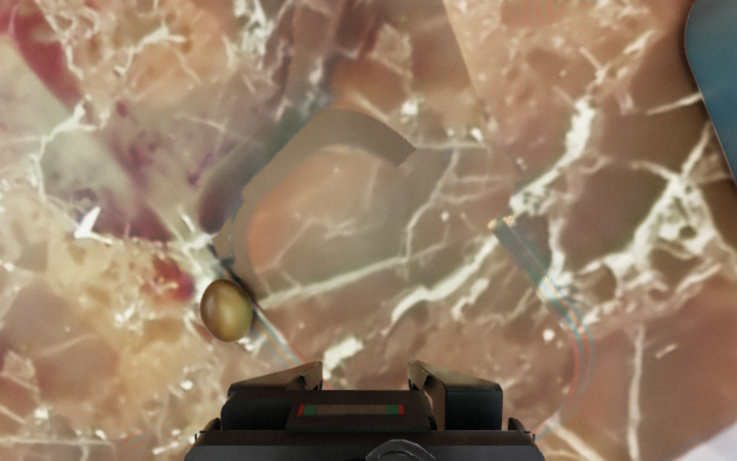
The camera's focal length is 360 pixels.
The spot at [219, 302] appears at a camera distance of 24.5 cm.
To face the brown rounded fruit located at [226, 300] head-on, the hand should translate 9.5 cm left and 2.9 cm up.
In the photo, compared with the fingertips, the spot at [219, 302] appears higher.
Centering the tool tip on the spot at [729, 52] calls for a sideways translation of 20.1 cm right.
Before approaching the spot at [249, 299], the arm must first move 8.3 cm left and 2.7 cm up.
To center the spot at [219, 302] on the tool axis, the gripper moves 10.0 cm left and 2.8 cm up.
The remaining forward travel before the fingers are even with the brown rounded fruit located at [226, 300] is 4.5 cm.
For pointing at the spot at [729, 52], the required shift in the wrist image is up.
